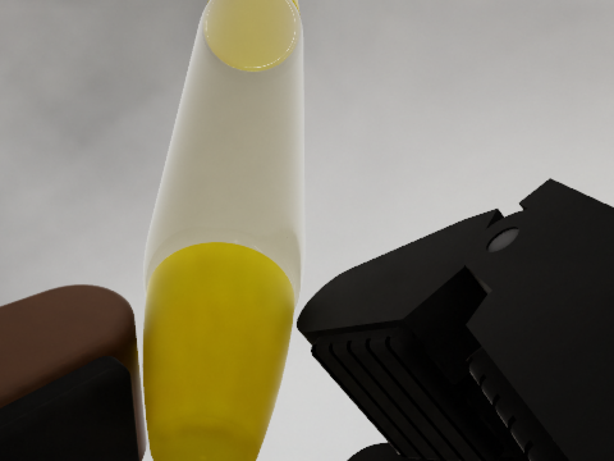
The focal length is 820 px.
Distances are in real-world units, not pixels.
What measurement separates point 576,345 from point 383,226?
0.715 ft

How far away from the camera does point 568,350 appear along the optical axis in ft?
0.21

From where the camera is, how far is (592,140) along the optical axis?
26.1cm

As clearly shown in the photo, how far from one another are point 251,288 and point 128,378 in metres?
0.02

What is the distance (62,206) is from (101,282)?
1.41 inches

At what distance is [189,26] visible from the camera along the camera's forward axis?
0.24 m

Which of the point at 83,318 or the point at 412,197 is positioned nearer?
the point at 83,318

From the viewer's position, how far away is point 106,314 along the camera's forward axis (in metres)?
0.10

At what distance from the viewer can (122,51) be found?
0.24 metres

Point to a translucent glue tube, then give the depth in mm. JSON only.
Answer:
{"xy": [255, 81], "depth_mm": 144}

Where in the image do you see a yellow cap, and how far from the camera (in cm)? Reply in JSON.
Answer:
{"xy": [225, 332], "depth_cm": 9.8}

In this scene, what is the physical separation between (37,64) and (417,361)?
0.19m

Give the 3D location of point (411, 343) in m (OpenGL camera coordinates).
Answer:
(0.012, -0.013, -0.092)

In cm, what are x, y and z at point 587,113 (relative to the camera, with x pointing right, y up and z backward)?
(8.6, 3.6, -25.5)

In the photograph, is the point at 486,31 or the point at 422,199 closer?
the point at 486,31

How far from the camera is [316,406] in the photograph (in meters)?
0.34

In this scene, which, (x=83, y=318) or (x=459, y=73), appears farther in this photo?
(x=459, y=73)

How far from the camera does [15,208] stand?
0.912 feet

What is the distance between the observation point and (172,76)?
24.7 cm
